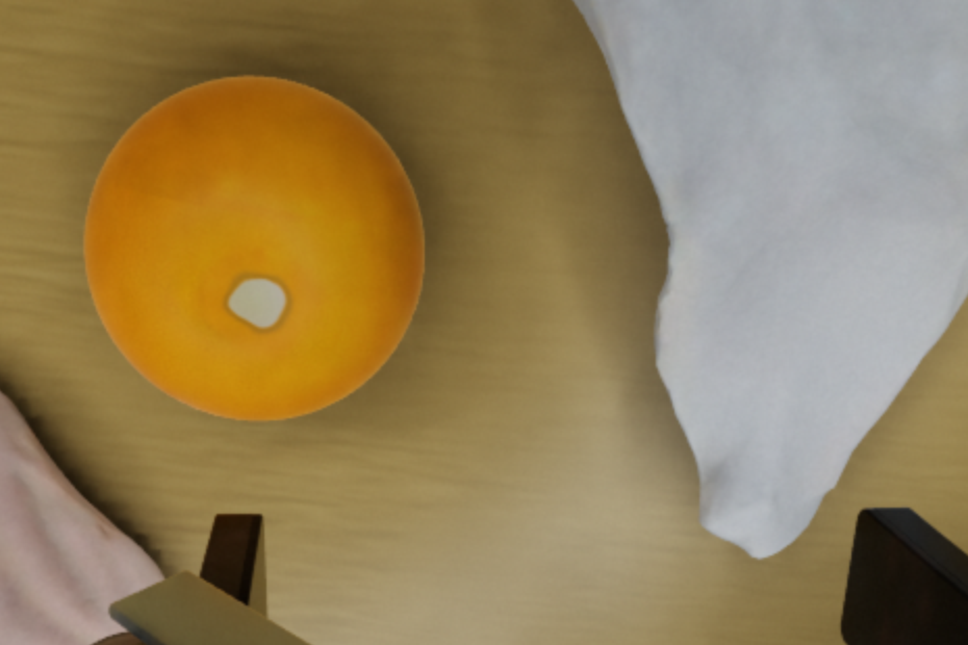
### Please give the three-axis offset from the jaws to the orange fruit. Answer in millimeters.
Left by 43 millimetres, up by 47 millimetres, forward by 59 millimetres

### pixel x=100, y=136 less than 80 millimetres from the end effector fingertips
Yes or no?
No

